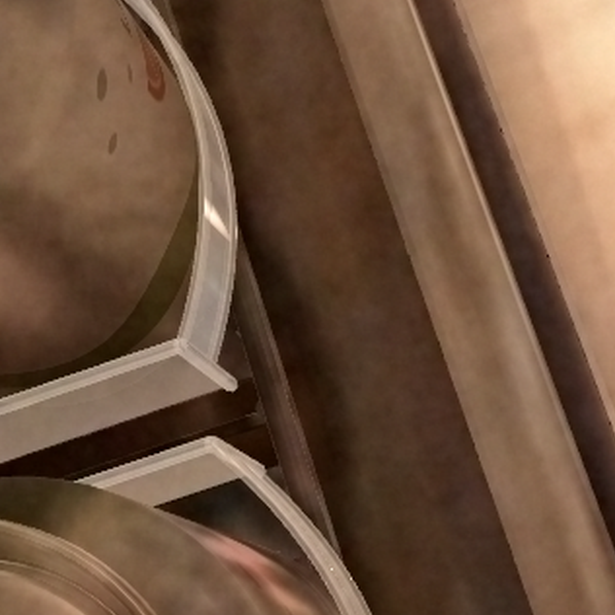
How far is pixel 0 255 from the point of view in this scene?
19.9 cm

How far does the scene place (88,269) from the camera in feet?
0.731

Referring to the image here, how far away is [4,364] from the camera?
0.240m

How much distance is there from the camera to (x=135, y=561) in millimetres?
164

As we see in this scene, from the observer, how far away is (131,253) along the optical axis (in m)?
0.232

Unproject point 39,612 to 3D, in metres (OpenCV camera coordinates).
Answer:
(-0.027, 0.031, 0.160)

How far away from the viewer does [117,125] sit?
0.690 ft

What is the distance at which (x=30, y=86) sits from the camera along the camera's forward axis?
0.184 meters

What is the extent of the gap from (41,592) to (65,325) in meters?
0.078

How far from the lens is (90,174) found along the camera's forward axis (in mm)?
206

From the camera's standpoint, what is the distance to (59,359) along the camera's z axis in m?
0.246

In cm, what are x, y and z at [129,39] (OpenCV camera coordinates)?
(-2.4, -3.7, 21.8)

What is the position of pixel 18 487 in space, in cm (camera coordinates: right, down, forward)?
(-3.2, 2.0, 17.4)
